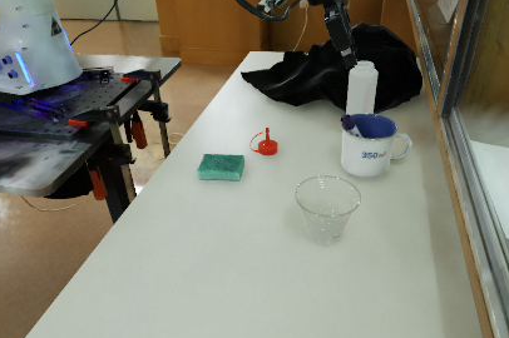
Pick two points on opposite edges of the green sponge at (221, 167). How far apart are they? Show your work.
Actual size ~ 8.3 cm
Opposite edges: (199, 166), (242, 168)
Apparent size = sqrt((242 - 199)**2 + (168 - 166)**2) = 43 px
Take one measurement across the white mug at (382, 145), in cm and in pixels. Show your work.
Actual size ~ 13.3 cm
Opposite edges: (342, 145), (411, 145)
Apparent size = 411 - 342 = 69 px
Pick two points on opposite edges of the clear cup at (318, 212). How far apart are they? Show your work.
Actual size ~ 9.9 cm
Opposite edges: (308, 233), (338, 176)
Apparent size = sqrt((338 - 308)**2 + (233 - 176)**2) = 64 px
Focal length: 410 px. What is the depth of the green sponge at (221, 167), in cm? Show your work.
Depth = focal length * actual size / apparent size = 410 * 8.3 / 43 = 79.1 cm
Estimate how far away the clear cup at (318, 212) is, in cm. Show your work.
Depth = focal length * actual size / apparent size = 410 * 9.9 / 64 = 63.4 cm
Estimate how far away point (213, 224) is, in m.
0.659
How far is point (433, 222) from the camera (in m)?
0.638
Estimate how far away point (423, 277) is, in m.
0.550
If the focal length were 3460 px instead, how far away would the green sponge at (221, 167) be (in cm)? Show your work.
Depth = focal length * actual size / apparent size = 3460 * 8.3 / 43 = 667.9 cm
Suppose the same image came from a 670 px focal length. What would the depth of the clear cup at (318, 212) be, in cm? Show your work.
Depth = focal length * actual size / apparent size = 670 * 9.9 / 64 = 103.6 cm
